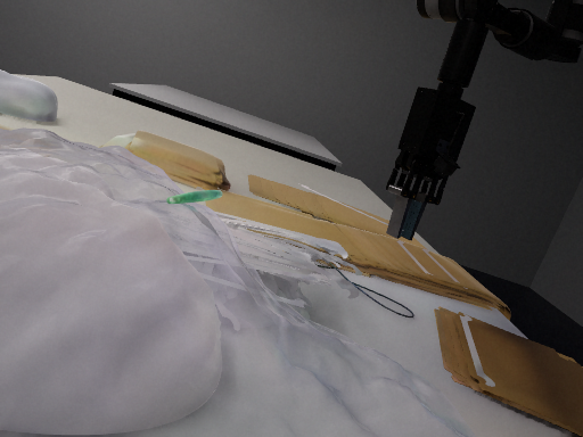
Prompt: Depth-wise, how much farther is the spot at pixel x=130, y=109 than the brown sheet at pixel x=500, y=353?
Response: Roughly 134.8 centimetres

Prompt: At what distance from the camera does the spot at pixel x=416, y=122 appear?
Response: Roughly 73.6 centimetres

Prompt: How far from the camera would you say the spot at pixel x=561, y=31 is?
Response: Roughly 95.5 centimetres

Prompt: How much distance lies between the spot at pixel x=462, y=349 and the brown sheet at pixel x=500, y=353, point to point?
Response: Roughly 7.4 centimetres

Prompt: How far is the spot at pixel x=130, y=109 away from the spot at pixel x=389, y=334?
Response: Roughly 173.3 centimetres

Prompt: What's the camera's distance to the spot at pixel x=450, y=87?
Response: Roughly 73.5 centimetres

